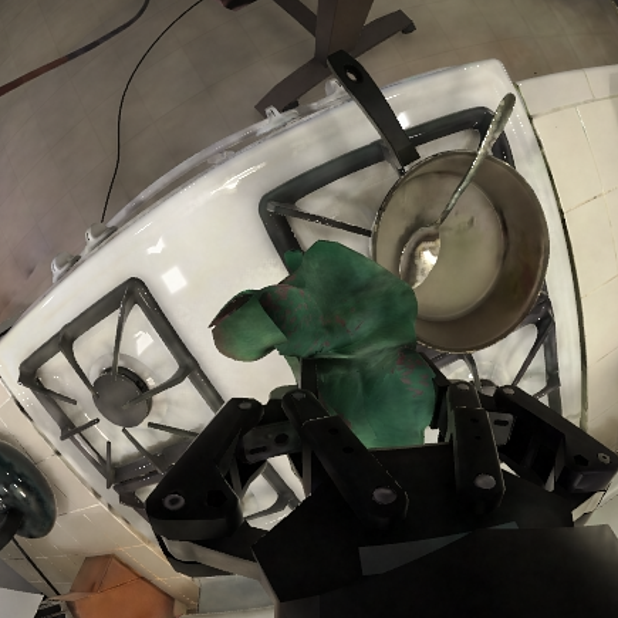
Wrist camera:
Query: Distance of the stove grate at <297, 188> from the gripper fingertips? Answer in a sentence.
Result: I'd put it at 7.9 inches.
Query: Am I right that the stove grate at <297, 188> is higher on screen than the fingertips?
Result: Yes.
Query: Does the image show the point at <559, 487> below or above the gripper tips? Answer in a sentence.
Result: In the image, the point at <559, 487> is below the gripper tips.
